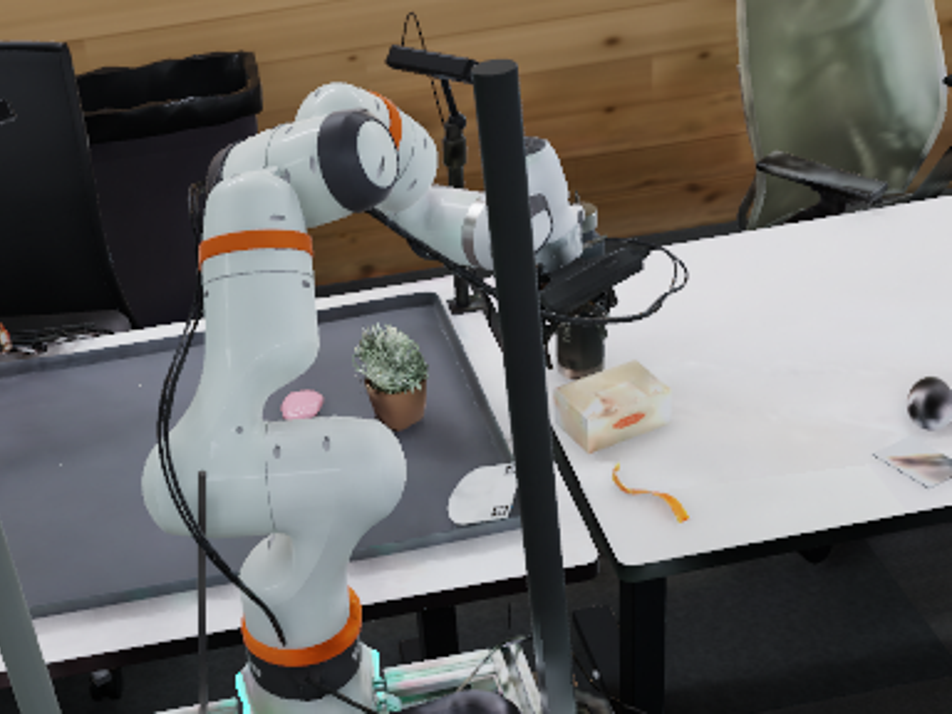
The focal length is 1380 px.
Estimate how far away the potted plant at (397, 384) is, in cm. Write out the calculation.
Real span ≈ 14.9 cm
Edge pixels: (372, 329), (416, 423)
Apparent span = √((416 - 372)² + (423 - 329)²) = 104 px
Depth = focal length × real span / apparent span = 1380 × 14.9 / 104 = 197.7 cm
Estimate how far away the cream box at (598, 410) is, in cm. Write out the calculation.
Real span ≈ 15.8 cm
Edge pixels: (558, 426), (666, 385)
Apparent span = √((666 - 558)² + (426 - 385)²) = 116 px
Depth = focal length × real span / apparent span = 1380 × 15.8 / 116 = 188.0 cm
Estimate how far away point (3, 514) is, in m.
1.92
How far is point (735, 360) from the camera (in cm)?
204.0
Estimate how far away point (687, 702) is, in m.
2.46
